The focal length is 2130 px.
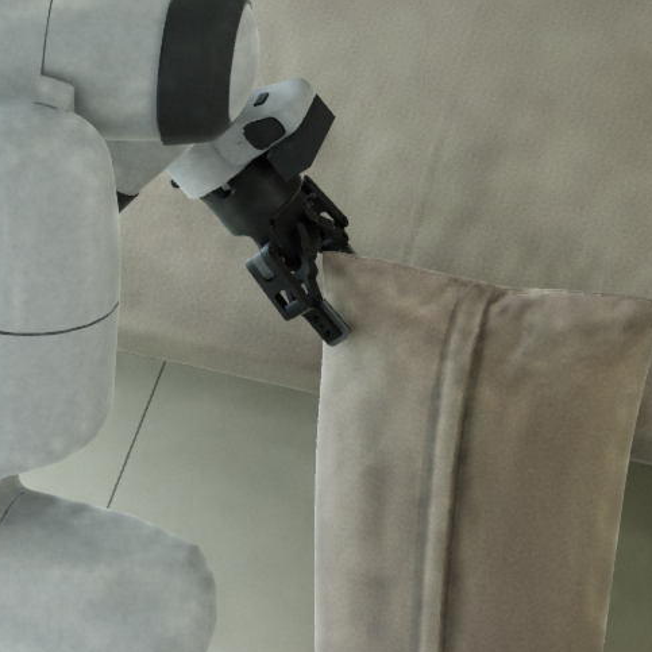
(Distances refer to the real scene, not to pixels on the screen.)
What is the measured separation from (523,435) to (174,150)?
1.210 feet

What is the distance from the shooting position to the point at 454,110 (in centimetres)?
194.6

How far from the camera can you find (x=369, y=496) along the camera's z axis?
1789 millimetres

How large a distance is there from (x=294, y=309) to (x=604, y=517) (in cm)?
32.0

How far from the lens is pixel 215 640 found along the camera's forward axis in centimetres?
208.8

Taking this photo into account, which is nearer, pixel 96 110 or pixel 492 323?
pixel 96 110

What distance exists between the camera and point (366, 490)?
5.866 feet

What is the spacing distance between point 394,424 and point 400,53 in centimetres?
41.7

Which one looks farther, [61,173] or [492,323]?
[492,323]

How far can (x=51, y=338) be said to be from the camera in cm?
115.5

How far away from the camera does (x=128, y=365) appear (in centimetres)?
228.6

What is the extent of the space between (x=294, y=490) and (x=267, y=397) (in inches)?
4.72

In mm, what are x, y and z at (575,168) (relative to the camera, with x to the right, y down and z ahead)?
(223, -141, 1903)

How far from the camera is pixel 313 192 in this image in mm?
1783

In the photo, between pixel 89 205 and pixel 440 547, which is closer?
pixel 89 205

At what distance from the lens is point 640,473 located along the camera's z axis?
2.176 meters

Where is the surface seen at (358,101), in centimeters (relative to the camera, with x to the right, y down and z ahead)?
(3.0, -20.6, 195.7)
